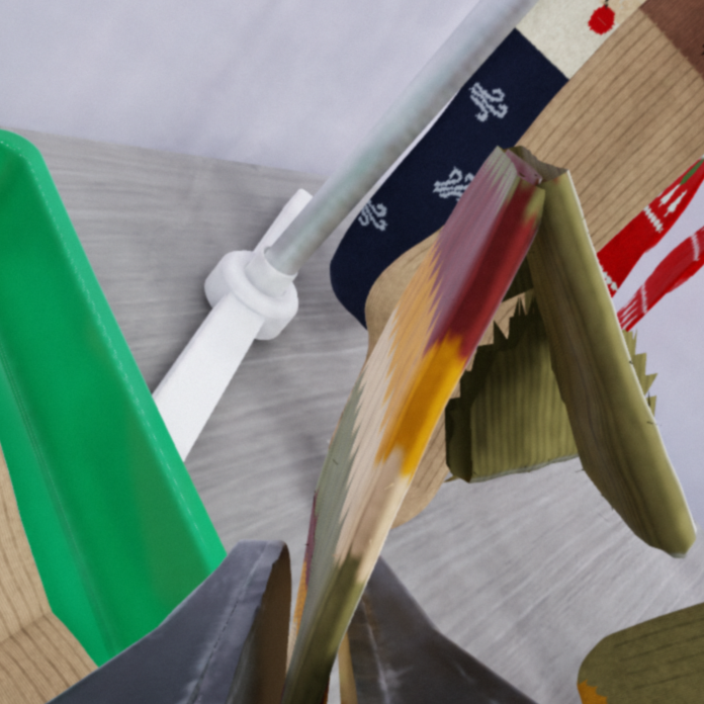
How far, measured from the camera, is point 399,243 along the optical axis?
20.36 inches

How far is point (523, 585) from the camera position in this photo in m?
0.546

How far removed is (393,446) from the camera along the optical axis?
0.228ft

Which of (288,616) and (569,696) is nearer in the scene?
(288,616)

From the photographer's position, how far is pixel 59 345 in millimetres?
371

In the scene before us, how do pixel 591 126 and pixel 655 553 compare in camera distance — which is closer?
pixel 591 126

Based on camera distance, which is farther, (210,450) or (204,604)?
(210,450)

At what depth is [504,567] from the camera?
54.5 centimetres

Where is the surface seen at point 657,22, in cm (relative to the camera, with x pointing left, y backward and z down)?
(-12.1, -32.8, -13.1)

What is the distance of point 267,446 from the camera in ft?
1.558

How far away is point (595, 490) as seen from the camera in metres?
0.705

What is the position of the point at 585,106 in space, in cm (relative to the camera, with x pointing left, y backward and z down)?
(-9.7, -34.4, -10.2)

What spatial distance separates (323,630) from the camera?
2.97 inches

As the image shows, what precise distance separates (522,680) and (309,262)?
340mm

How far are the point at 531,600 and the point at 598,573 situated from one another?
0.102m

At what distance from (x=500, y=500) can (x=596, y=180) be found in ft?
0.978

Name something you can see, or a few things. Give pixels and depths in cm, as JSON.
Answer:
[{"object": "green striped sock", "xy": [523, 412], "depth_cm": 9.2}, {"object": "red sock", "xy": [697, 243], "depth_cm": 61.9}]

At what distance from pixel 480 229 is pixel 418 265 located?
0.308 m
